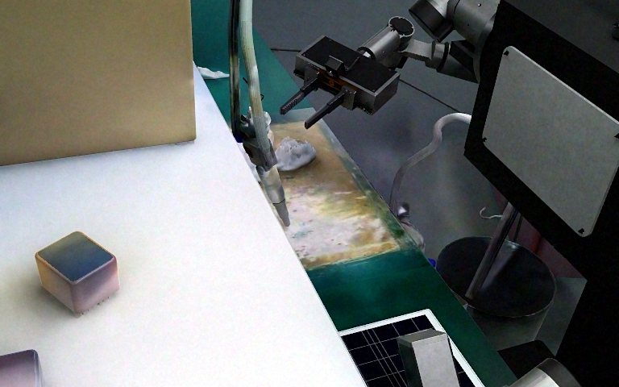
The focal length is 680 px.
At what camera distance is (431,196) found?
255.4cm

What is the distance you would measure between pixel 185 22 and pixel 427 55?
79.1 centimetres

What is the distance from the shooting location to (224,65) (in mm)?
1725

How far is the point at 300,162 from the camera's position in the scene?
1360 millimetres

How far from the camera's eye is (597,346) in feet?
3.781

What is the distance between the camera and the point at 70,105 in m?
0.571

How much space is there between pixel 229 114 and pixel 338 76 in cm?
48.6

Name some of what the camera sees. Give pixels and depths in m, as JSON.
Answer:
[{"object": "hose", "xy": [244, 5], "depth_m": 0.926}, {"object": "small block", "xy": [68, 271], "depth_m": 0.444}]

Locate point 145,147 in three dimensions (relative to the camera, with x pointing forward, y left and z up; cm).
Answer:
(62.2, 15.0, 4.2)

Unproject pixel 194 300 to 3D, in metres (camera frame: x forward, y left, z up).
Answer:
(0.472, 0.080, -0.074)

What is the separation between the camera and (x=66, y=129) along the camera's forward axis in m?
0.583

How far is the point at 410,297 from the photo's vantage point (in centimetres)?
109.9

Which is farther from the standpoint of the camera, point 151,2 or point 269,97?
point 269,97

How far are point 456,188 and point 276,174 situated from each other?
5.307 ft

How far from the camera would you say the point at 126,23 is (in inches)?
21.55

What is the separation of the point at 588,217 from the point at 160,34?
49.0 centimetres

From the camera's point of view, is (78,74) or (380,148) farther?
(380,148)

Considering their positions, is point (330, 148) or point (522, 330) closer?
point (330, 148)
